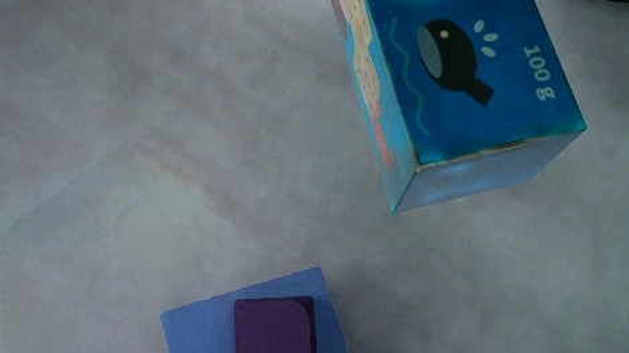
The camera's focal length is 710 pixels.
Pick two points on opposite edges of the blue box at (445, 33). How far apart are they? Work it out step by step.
Physical span ≈ 6.8 cm
Opposite edges: (348, 61), (537, 7)
Span in pixels = √((537 - 348)² + (61 - 7)²) = 197 px
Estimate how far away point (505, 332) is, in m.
0.344
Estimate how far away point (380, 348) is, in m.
0.345
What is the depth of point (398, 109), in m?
0.209
